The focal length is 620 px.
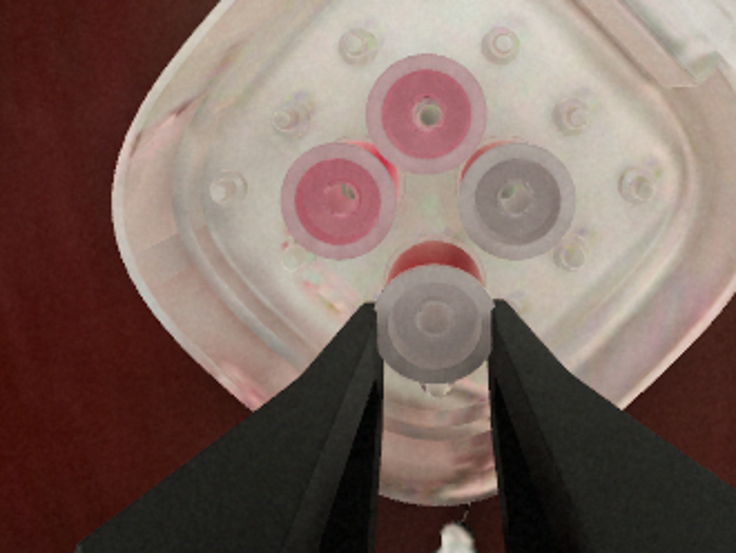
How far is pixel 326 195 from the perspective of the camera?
0.396 ft

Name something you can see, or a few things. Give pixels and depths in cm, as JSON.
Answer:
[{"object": "pink thread spool", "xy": [462, 94], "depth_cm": 11.3}, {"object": "red thread spool", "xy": [433, 311], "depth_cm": 12.6}]

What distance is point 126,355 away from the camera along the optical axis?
6.57 inches

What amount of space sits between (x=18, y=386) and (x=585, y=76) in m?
0.188

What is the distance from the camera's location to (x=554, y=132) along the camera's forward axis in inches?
5.29

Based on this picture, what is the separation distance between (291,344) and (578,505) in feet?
0.345

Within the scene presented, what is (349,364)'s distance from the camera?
87 mm

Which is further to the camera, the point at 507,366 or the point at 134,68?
the point at 134,68

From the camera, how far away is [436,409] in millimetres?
156

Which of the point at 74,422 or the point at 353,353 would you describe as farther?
the point at 74,422

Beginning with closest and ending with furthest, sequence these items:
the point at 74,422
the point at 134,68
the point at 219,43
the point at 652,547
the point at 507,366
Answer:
the point at 652,547 → the point at 507,366 → the point at 219,43 → the point at 134,68 → the point at 74,422

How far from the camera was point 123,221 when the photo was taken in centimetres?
12.2

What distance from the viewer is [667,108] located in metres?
0.127

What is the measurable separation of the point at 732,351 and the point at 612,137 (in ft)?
0.229

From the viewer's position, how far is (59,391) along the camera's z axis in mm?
174

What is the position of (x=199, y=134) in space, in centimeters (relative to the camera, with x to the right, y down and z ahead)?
(-4.0, -3.2, 13.8)

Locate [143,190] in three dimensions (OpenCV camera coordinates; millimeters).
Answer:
(-49, -18, 129)
